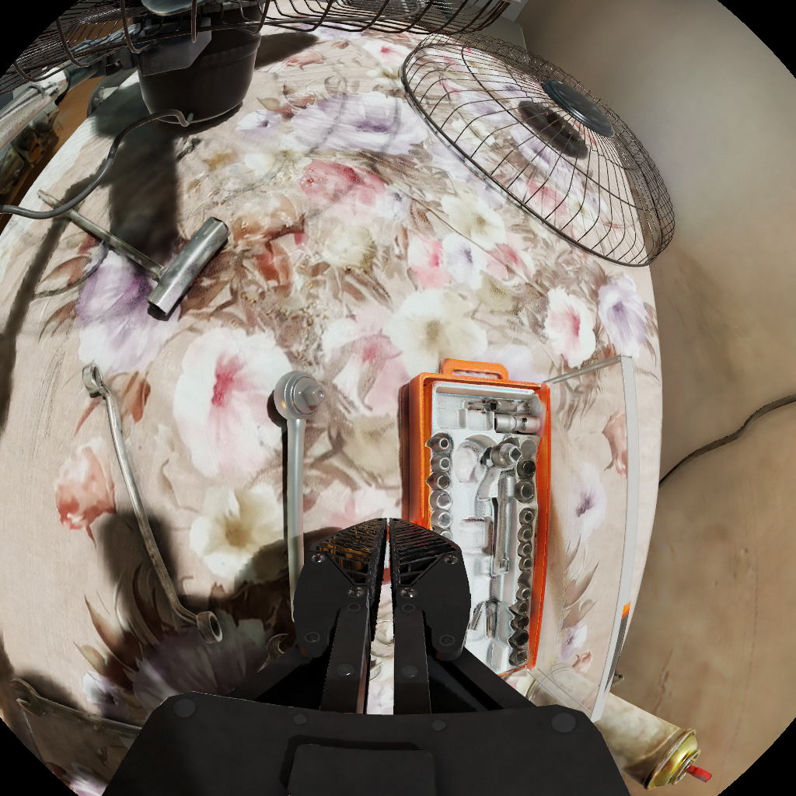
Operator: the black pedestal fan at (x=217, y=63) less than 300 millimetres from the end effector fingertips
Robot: Nope
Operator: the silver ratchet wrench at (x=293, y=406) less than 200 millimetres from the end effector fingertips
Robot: Yep
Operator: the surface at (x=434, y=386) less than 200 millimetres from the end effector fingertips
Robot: Yep
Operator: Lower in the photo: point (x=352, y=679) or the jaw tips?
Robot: Point (x=352, y=679)
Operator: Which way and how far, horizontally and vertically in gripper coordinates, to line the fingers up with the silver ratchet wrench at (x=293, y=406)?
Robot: Left by 58 millimetres / up by 55 millimetres
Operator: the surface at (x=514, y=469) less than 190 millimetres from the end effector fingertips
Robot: Yep
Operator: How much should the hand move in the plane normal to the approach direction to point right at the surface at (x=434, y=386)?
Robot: Right by 30 millimetres / up by 64 millimetres
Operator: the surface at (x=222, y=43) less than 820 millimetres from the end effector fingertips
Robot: Yep
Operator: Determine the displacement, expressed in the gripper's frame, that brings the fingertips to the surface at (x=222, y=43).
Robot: Left by 140 millimetres / up by 356 millimetres / forward by 32 millimetres
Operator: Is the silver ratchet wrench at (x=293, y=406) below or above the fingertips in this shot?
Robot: Above
